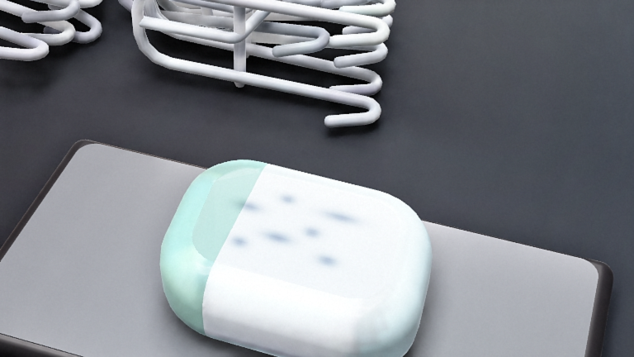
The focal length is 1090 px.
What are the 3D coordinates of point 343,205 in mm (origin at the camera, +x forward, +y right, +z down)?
(247, 6, 6)

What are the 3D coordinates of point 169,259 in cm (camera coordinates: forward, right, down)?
(23.8, -3.2, 1.8)

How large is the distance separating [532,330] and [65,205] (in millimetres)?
119

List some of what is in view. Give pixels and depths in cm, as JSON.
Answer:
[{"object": "white wire hook", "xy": [30, 54], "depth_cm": 31.0}]

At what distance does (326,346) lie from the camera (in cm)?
22.8

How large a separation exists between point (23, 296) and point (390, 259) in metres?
0.09

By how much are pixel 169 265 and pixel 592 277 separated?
0.10 meters

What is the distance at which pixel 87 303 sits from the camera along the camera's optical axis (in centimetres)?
25.3

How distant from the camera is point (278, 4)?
0.30 metres

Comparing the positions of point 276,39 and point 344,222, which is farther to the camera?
point 276,39

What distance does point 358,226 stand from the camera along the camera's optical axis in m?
0.24

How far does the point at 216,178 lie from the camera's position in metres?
0.25

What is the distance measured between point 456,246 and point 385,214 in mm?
30

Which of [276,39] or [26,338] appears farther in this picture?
[276,39]

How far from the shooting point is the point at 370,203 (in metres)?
0.25

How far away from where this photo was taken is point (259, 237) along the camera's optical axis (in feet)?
0.79

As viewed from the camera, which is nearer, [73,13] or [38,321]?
[38,321]

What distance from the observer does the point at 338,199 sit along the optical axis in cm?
24.8
